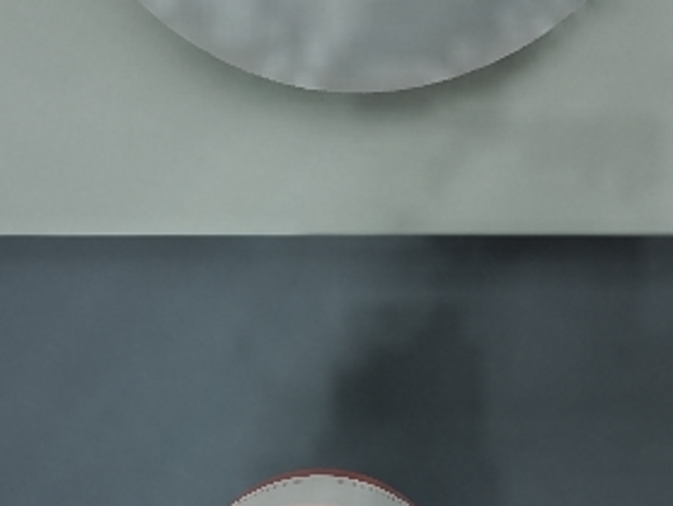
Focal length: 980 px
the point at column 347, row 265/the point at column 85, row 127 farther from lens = The point at column 347, row 265.
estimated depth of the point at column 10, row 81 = 7 inches.
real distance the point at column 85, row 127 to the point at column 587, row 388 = 5 inches.
